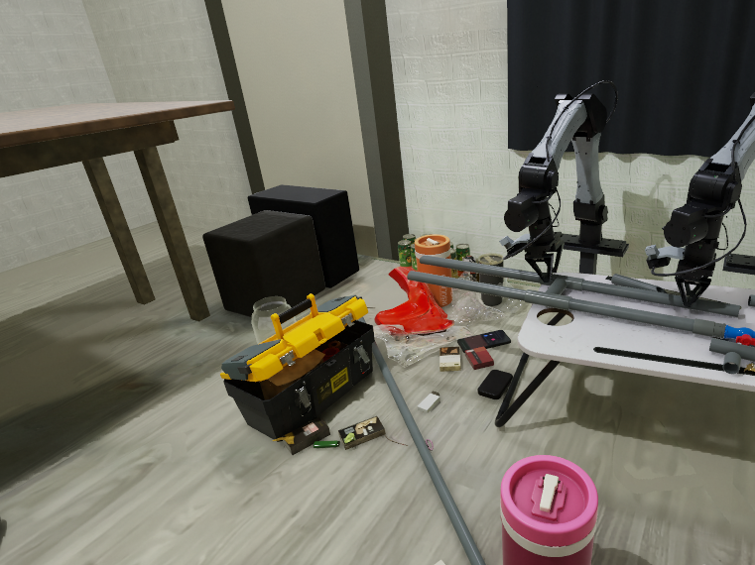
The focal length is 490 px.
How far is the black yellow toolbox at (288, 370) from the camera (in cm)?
116.9
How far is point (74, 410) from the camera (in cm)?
131.0
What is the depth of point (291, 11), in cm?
182.9
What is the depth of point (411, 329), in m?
1.498
